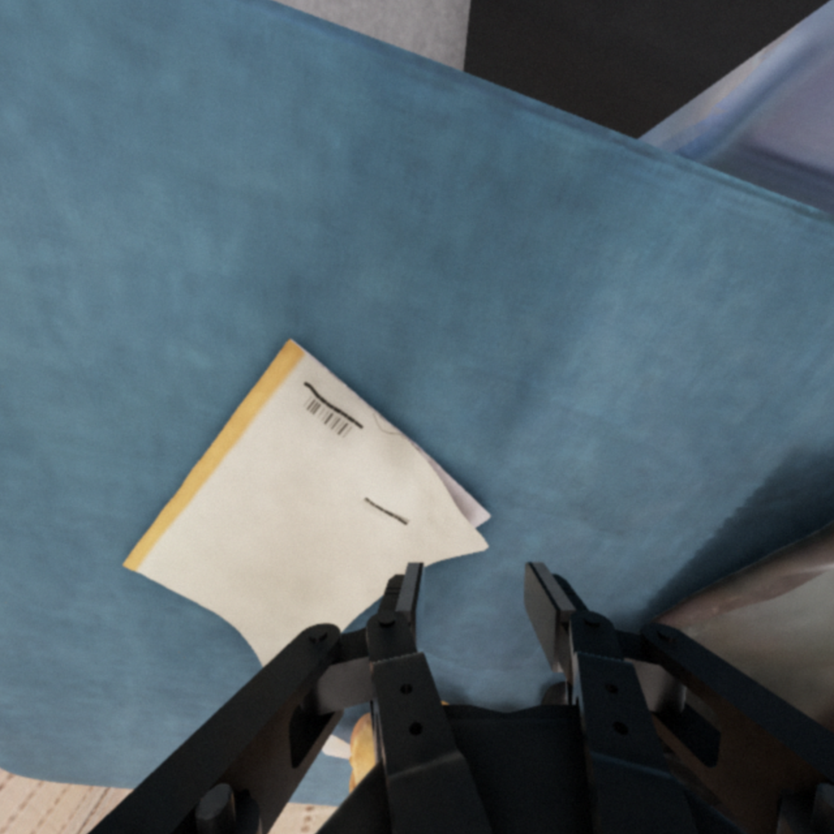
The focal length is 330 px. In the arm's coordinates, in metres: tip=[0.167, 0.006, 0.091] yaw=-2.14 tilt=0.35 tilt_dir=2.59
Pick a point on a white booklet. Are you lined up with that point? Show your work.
White booklet: at (239, 545)
Going straight down, the gripper lands at: (465, 496)
Offset right in the image ≈ -0.148 m
Offset up in the image ≈ -0.041 m
Image right, in the arm's axes = (cos(yaw), sin(yaw)) = (cos(-2.14), sin(-2.14)) = (-0.539, -0.842)
Image up, in the arm's axes = (-sin(yaw), cos(yaw)) = (0.842, -0.539)
Move = offset right · image right + offset up · image up = -0.148 · (-0.539, -0.842) + (-0.041) · (0.842, -0.539) = (0.045, 0.147) m
Target = tip + move = (0.167, 0.006) + (0.045, 0.147) = (0.212, 0.153) m
Length of the move = √(0.045² + 0.147²) = 0.154 m
Lined up (within 0.02 m)? 0.154 ≥ 0.02, so no
